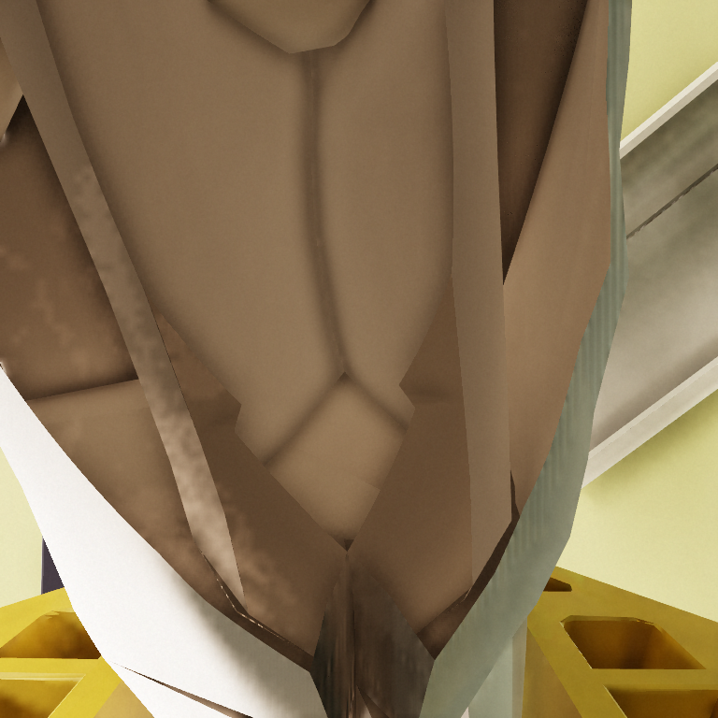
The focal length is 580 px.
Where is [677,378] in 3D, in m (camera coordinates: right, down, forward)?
(0.132, 0.008, 0.240)

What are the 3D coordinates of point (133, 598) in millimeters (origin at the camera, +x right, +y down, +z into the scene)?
(-7, 7, 18)

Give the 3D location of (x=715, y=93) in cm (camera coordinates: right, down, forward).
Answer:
(13.7, -10.2, 22.3)

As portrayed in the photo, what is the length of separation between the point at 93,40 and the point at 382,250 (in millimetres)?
15

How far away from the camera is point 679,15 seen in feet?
0.751

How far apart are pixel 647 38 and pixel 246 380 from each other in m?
0.267

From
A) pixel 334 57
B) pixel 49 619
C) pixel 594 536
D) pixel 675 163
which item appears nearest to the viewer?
pixel 334 57

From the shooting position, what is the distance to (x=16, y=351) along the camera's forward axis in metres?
0.042

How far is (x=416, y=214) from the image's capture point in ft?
0.086

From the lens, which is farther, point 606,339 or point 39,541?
point 39,541

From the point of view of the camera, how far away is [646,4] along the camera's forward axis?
230 millimetres

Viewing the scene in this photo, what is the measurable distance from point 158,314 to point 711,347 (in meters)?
0.267

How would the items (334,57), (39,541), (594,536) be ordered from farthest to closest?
1. (39,541)
2. (594,536)
3. (334,57)

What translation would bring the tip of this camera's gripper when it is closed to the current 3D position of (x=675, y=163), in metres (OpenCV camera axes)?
(0.128, -0.113, 0.140)

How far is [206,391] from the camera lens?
0.059 ft

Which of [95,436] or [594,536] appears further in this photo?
[594,536]

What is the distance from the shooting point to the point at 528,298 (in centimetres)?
3.7

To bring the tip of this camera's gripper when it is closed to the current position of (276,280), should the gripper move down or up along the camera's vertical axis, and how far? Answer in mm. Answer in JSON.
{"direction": "up", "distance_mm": 39}

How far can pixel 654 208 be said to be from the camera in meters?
0.231

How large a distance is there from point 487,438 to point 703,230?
25.2 cm

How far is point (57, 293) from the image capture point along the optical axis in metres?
0.042

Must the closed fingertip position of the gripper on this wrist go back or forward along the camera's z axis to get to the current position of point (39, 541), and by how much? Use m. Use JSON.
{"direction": "forward", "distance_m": 0.187}

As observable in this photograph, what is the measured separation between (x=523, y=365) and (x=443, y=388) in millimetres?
17

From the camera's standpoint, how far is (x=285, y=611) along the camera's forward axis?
0.021 m

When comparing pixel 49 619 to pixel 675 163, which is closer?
pixel 49 619

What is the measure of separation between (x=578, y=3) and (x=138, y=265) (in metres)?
0.036

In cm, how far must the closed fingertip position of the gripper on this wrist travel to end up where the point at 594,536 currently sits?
19.8
